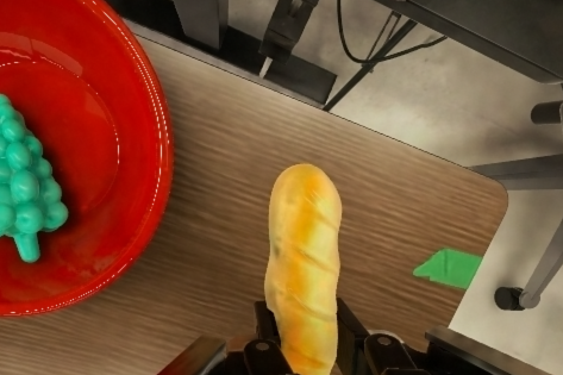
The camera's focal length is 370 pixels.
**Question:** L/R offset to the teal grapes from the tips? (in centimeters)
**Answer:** 13.6 cm to the left or so.

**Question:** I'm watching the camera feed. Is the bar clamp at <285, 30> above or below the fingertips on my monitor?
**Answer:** The bar clamp at <285, 30> appears above the fingertips in the photo.

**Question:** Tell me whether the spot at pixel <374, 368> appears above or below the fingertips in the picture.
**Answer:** In the picture, the spot at pixel <374, 368> is below the fingertips.

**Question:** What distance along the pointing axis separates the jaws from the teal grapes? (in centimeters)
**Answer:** That'd be 3.6 cm.

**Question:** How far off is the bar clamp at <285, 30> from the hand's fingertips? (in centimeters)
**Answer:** My estimate: 17.8 cm.

